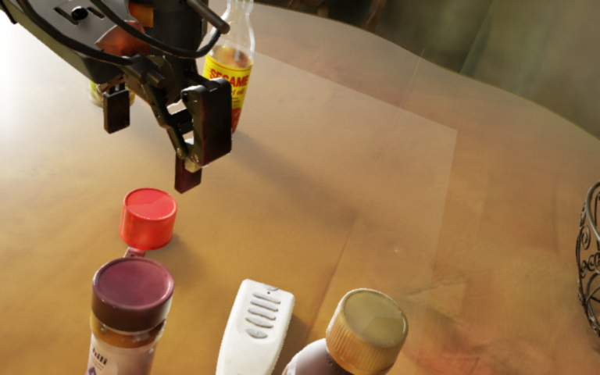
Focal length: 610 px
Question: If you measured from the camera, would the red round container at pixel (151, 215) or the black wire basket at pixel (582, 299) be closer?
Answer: the red round container

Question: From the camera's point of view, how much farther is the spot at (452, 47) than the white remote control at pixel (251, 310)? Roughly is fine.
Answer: about 171 centimetres

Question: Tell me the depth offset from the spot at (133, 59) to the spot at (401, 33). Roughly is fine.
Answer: about 179 centimetres

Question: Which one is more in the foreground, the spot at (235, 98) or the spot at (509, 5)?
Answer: the spot at (235, 98)

